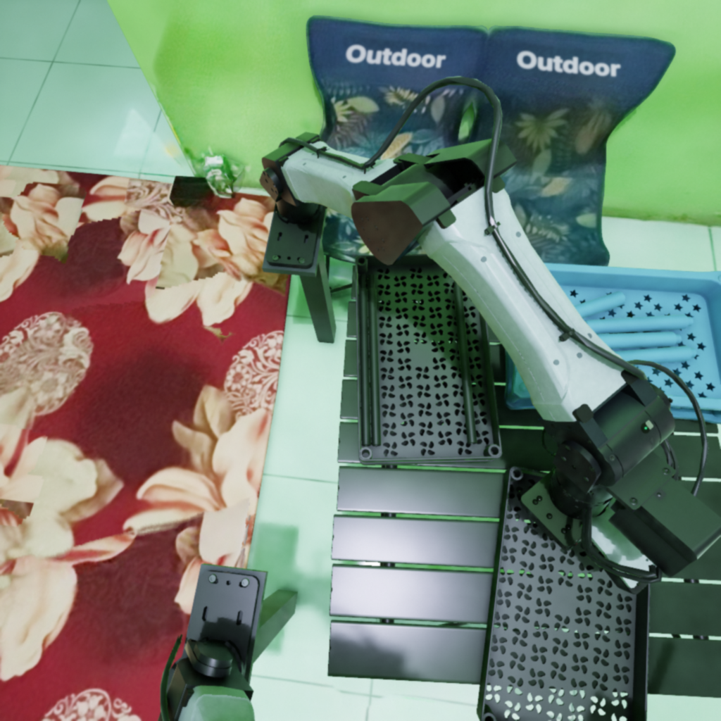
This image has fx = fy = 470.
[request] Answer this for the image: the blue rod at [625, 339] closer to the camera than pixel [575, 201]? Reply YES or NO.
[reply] YES
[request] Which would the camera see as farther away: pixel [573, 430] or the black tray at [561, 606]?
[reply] the black tray at [561, 606]
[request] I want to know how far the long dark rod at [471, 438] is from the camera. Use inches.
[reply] roughly 22.9in
